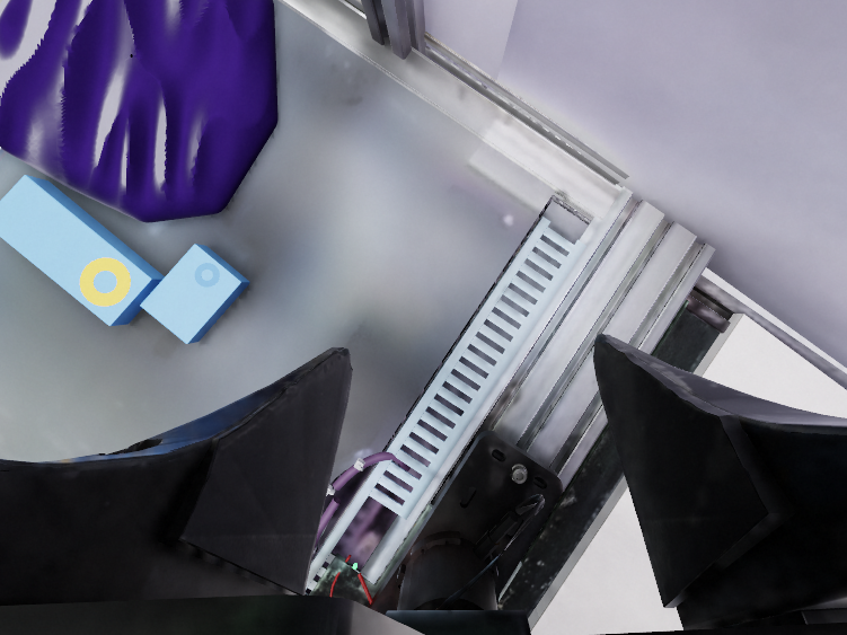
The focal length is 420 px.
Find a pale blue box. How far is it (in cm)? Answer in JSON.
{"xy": [204, 285], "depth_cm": 28.7}
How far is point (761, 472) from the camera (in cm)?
6.7
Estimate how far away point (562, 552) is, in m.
0.323
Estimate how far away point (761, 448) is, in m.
0.068
